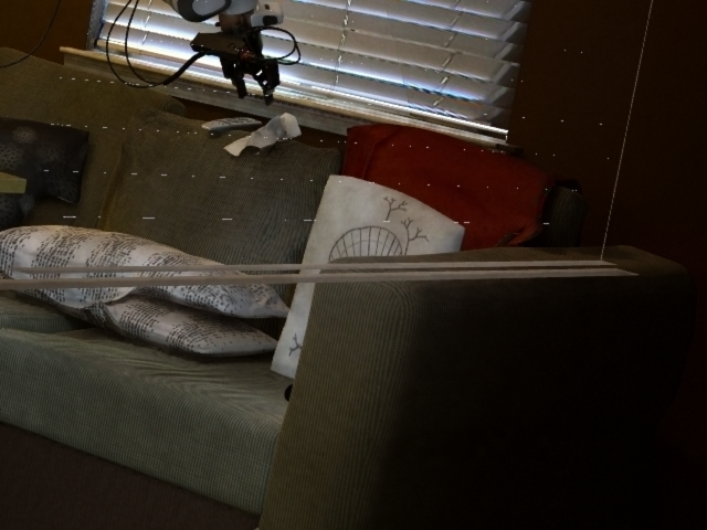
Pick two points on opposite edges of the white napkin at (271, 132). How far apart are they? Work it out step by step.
Actual span ≈ 16.0 cm
Edge pixels: (229, 153), (297, 121)
Span in the image = √((297 − 229)² + (153 − 121)²) = 75 px
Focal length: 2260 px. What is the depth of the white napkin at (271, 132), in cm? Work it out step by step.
Distance = focal length × actual span ÷ span in the image = 2260 × 16.0 ÷ 75 = 482.1 cm
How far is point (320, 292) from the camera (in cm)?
369.3
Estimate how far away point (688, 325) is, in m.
4.358
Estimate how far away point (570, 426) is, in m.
4.127
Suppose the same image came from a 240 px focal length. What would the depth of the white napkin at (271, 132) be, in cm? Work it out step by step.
Distance = focal length × actual span ÷ span in the image = 240 × 16.0 ÷ 75 = 51.2 cm
